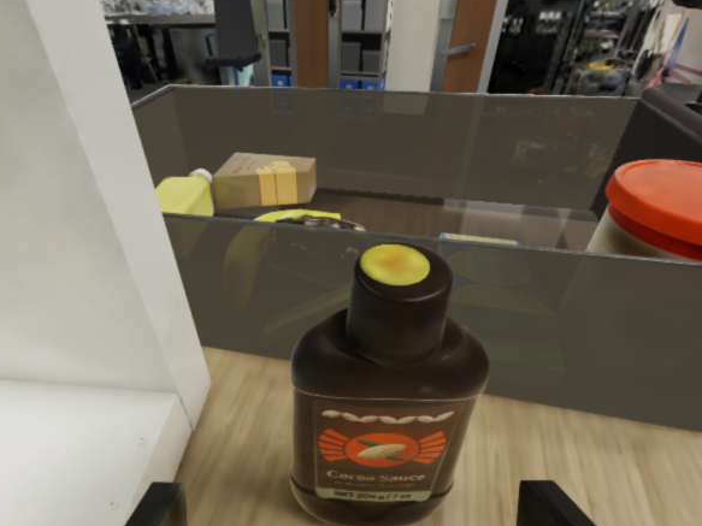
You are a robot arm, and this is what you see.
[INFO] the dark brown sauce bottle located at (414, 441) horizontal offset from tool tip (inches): 1.1 right
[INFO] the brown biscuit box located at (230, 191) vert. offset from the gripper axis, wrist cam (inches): 4.7 up
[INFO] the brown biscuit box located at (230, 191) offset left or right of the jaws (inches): 4.1 left
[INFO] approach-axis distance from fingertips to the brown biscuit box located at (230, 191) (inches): 13.9
